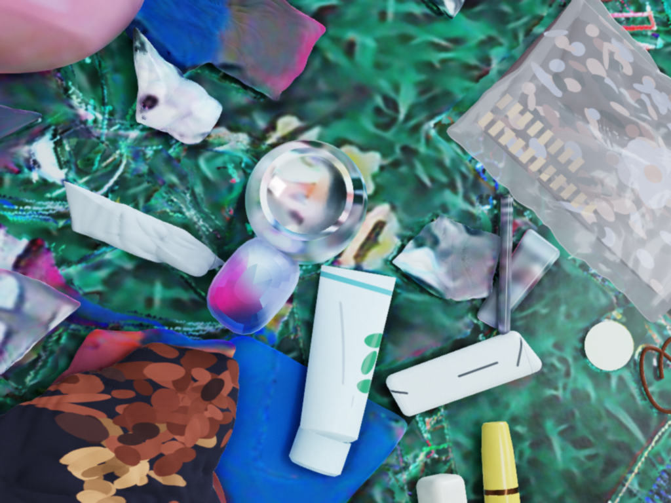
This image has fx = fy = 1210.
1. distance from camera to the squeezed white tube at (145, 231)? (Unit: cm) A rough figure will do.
~59 centimeters
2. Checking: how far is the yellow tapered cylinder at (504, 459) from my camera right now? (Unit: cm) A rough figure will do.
~62 centimeters
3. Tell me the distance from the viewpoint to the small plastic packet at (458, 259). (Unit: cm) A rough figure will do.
~64 centimeters
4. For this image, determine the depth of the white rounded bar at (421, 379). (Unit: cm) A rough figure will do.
~63 centimeters
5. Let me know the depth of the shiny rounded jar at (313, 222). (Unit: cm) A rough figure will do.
~58 centimeters
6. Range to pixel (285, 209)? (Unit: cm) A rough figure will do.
~58 centimeters
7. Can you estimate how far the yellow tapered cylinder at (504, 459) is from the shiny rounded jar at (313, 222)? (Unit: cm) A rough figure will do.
~16 centimeters
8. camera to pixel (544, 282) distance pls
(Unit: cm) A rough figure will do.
~64 centimeters
